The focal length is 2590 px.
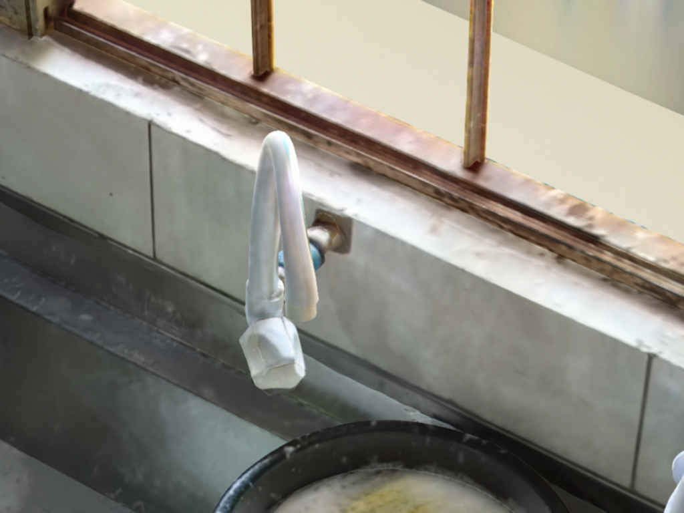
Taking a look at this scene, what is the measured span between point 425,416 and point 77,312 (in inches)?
13.41

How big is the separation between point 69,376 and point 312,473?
31.9 cm

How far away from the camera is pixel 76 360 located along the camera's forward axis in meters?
2.21

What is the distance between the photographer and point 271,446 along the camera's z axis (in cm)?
211.6

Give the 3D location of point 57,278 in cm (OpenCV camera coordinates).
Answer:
(-24.5, 1.9, 223.4)

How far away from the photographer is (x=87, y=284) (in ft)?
7.26

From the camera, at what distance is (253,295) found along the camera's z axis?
6.231 feet

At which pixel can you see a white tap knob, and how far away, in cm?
[286,365], 187.2 cm

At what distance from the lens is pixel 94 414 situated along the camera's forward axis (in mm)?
2244

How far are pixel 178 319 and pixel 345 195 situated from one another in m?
0.25

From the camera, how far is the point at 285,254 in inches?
66.96

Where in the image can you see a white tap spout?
(285,203)

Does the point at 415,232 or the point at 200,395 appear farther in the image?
the point at 200,395

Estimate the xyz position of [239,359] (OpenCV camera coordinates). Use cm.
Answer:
(-8.5, 8.5, 214.7)

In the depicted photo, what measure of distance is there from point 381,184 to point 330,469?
0.737ft

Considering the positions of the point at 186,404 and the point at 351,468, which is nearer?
the point at 351,468

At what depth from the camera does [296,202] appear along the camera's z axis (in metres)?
1.71

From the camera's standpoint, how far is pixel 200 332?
7.074ft

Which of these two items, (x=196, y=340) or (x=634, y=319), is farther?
(x=196, y=340)
